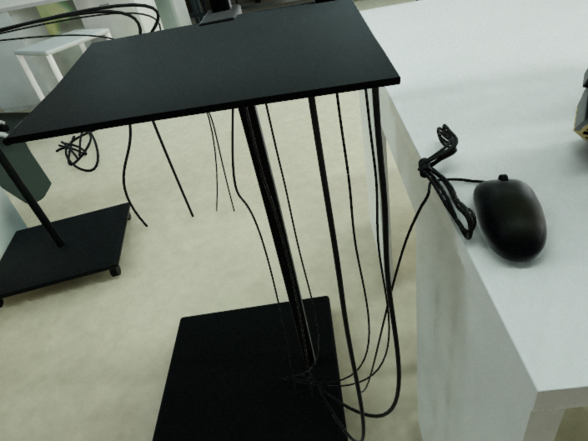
how far away is the surface at x=440, y=8 from the camera in this shot
I need it in m.
1.113 meters

distance camera the surface at x=294, y=424
I need it in m.
1.001 meters

Say how far the surface at x=342, y=32 is from the surface at x=450, y=326. I need it in m.
0.375 meters

From this vantage point, how far off is the surface at x=342, y=32? I need it in m.
0.477 meters

Distance between the surface at x=294, y=424 and the surface at x=440, y=8 please
I need it in m.
1.089 meters

How far is the surface at x=450, y=326 from me, looking through this camera? I need it in m.
0.545 meters

